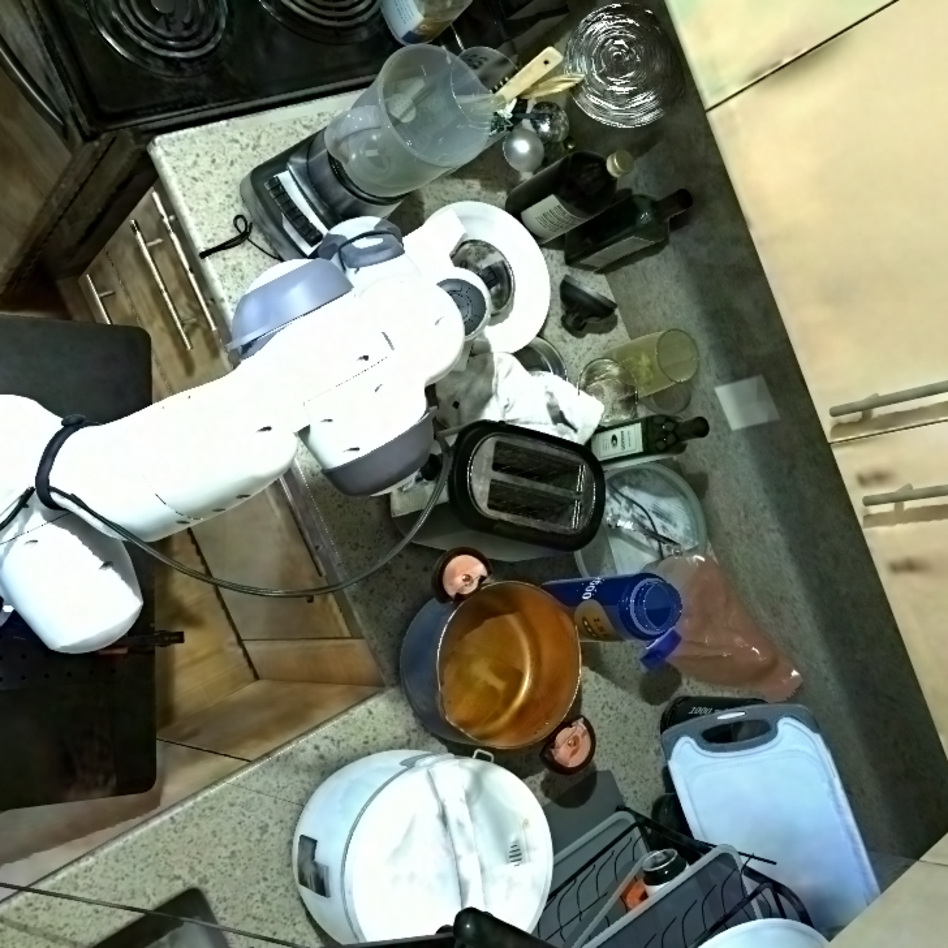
How wide does the blender jar at column 443, row 116 measure? (in feet) Reply in plain English. -> Roughly 0.4 feet.
Say which is nearer to the lens: the blender jar at column 443, row 116 or the copper lined pot at column 498, row 681. Reply in plain English. -> The blender jar sits closer.
How wide should I open the fingers to get around the copper lined pot at column 498, row 681? (in feet) Reply in plain English. -> Close to 0.8 feet.
